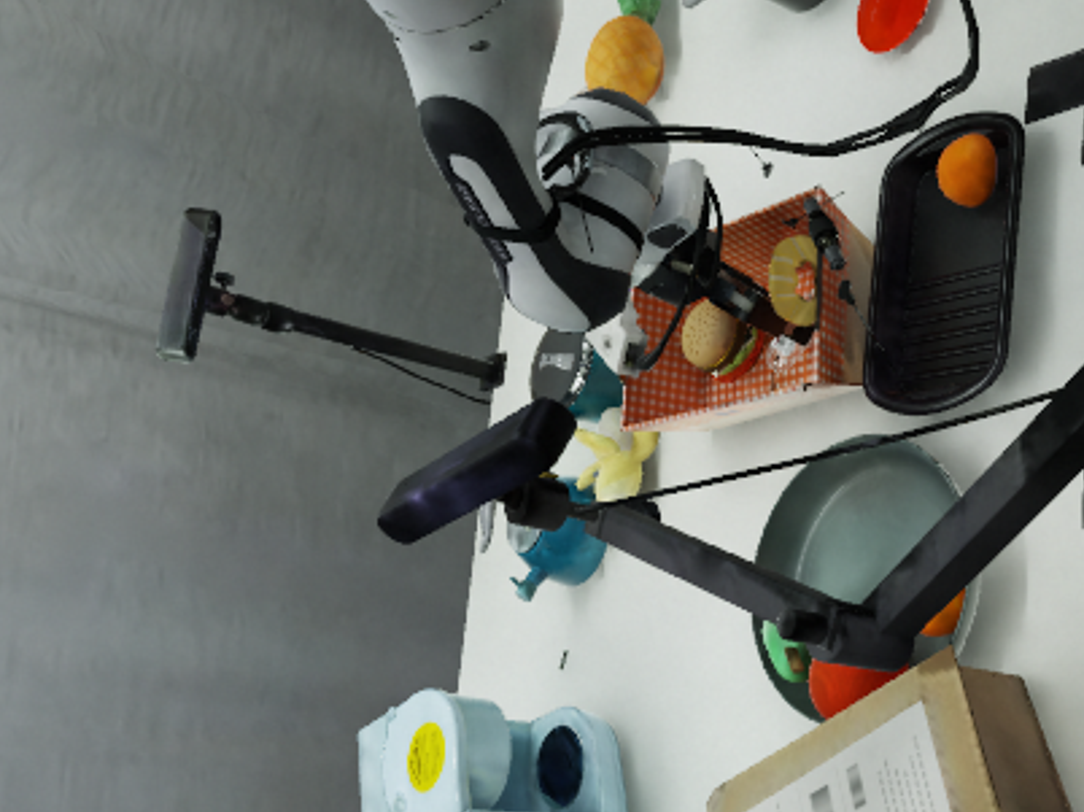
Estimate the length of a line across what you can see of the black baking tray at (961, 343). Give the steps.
Physical size ≈ 25.7 cm
Edge pixels: (930, 415), (955, 116)
Size in the image = √((955 - 930)² + (415 - 116)²) = 300 px
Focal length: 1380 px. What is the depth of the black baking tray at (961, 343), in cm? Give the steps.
Depth = focal length × physical size / size in the image = 1380 × 25.7 / 300 = 118.2 cm
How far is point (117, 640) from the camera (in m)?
1.865
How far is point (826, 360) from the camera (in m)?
1.151
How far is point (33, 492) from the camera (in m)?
1.823
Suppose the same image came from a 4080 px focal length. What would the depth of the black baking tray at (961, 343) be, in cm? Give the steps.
Depth = focal length × physical size / size in the image = 4080 × 25.7 / 300 = 349.5 cm
